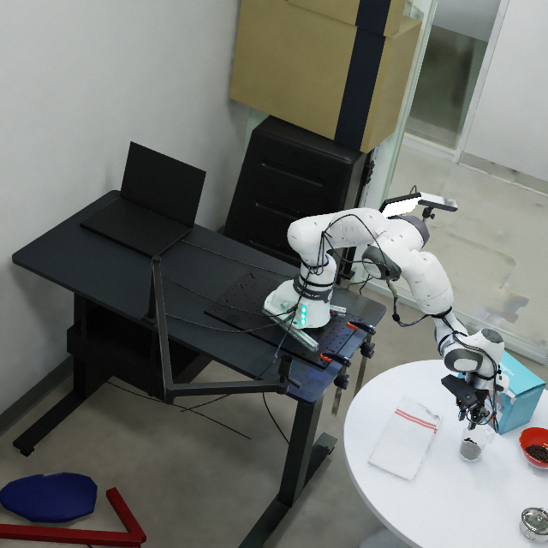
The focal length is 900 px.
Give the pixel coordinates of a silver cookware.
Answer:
(534, 516)

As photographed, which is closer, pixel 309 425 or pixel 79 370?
pixel 309 425

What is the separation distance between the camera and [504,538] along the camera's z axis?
2.594 m

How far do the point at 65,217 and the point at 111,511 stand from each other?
3.688 ft

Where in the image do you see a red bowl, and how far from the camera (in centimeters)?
[527,439], 290.4 centimeters

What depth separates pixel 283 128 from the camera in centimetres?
408.8

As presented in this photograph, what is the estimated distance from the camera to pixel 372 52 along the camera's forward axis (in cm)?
373.3

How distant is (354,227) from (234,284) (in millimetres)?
714

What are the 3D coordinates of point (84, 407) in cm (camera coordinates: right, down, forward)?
(-79.8, 56.0, 377.2)

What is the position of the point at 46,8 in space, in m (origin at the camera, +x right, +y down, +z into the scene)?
(-0.720, -0.840, 2.841)

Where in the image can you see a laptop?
(157, 223)

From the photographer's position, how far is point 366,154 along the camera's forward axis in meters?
4.126

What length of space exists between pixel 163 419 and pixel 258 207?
1.110 metres

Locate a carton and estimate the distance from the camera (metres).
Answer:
[329,61], 3.855 metres

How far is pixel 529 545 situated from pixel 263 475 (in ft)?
4.225

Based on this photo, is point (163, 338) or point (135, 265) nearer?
point (163, 338)

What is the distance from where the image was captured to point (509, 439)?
2928mm

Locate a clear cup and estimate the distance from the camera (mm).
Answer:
(482, 437), 2831 mm

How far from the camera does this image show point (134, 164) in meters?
3.415

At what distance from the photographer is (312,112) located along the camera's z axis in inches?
158.19

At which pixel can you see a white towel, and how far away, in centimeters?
(407, 428), 288.5 centimeters

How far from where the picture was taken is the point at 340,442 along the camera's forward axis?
3.821m

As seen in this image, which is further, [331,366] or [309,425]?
[309,425]
